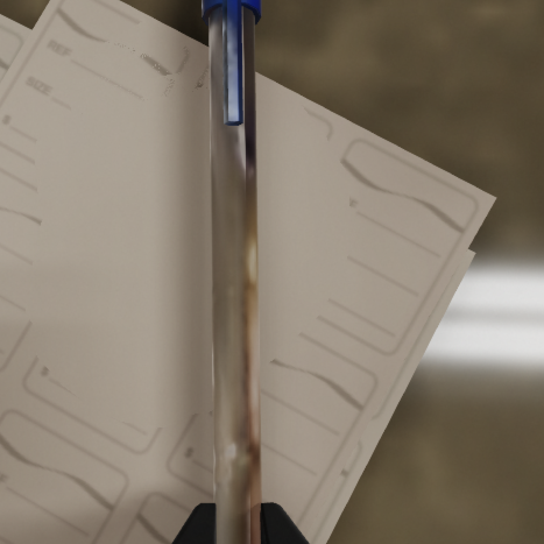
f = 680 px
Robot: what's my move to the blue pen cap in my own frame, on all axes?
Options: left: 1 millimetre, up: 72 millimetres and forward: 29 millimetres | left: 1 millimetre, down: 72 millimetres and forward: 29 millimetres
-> left: 1 millimetre, up: 72 millimetres and forward: 29 millimetres
